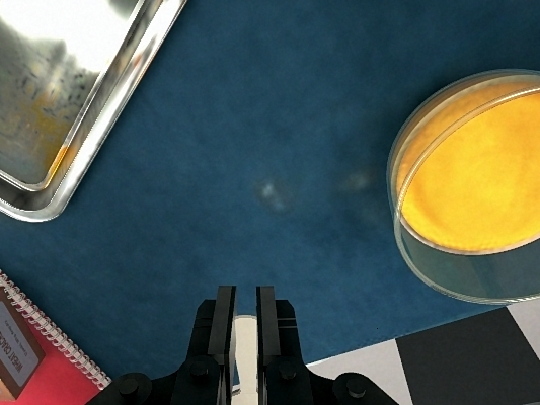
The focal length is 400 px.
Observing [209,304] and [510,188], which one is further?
[510,188]

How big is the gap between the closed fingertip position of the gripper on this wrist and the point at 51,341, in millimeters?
322

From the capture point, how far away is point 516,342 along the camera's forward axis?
1.517ft

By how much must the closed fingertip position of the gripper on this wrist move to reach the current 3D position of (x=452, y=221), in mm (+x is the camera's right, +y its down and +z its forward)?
(126, -31, 111)

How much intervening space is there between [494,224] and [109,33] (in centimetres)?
27.0

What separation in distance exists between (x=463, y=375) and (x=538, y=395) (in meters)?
0.070

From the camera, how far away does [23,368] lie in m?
0.363

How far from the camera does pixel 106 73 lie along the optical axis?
25.4 cm

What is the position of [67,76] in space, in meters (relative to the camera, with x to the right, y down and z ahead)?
(-0.132, -0.082, 0.256)

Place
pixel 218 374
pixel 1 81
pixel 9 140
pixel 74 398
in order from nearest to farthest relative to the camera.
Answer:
pixel 218 374 → pixel 1 81 → pixel 9 140 → pixel 74 398

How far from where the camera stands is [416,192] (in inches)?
9.92

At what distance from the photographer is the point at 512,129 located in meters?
0.228

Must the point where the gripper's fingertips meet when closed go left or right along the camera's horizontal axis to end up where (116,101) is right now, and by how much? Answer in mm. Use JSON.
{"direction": "left", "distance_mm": 89}

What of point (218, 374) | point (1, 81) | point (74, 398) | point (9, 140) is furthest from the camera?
point (74, 398)

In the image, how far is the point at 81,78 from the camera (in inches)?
10.10

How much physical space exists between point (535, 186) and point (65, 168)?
0.309 metres

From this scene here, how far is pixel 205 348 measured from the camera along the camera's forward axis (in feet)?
0.414

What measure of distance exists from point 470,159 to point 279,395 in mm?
192

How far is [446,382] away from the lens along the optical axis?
0.460 metres

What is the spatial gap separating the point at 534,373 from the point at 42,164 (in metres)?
0.511

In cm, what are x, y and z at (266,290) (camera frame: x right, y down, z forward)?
(-0.1, 3.2, 14.8)

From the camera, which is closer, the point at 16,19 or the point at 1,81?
the point at 16,19

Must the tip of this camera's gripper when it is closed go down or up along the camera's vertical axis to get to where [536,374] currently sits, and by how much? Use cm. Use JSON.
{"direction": "down", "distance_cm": 13.6}

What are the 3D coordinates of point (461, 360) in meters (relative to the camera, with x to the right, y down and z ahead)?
(0.222, 0.184, 0.472)

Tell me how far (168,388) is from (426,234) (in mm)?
206

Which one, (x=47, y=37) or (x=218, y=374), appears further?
(x=47, y=37)

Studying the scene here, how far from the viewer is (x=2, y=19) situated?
240 mm
